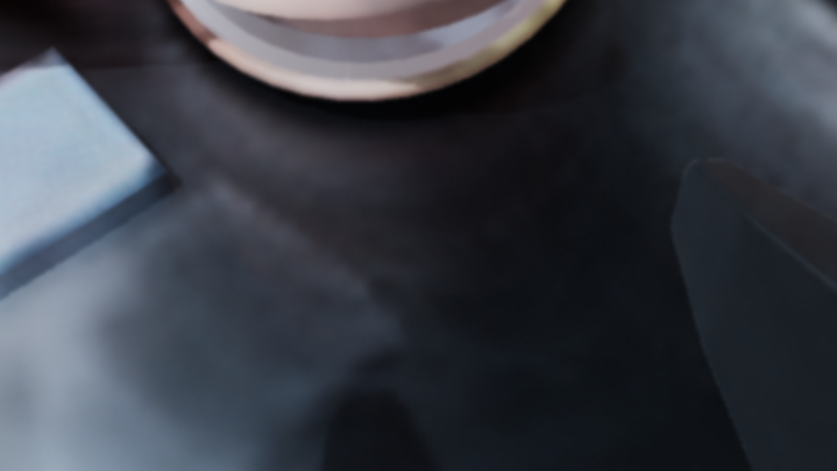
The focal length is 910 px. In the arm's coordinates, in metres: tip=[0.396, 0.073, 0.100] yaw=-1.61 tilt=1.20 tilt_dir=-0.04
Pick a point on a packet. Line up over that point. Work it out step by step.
Packet: pixel (12, 157)
Going straight down, the gripper lands at: (308, 412)
Error right in the image ≈ -0.061 m
Error up in the image ≈ 0.054 m
Image right, in the arm's axes = (cos(yaw), sin(yaw)) = (cos(-1.61), sin(-1.61)) = (-0.039, -0.999)
Image up, in the arm's axes = (-sin(yaw), cos(yaw)) = (0.999, -0.039)
Move = error right * image right + error up * image up = -0.061 * (-0.039, -0.999) + 0.054 * (0.999, -0.039) = (0.056, 0.059) m
Target = tip + move = (0.396, 0.073) + (0.056, 0.059) = (0.452, 0.132) m
Length of the move = sqrt(0.056^2 + 0.059^2) = 0.081 m
Already lined up (within 0.02 m)? 0.081 >= 0.02, so no
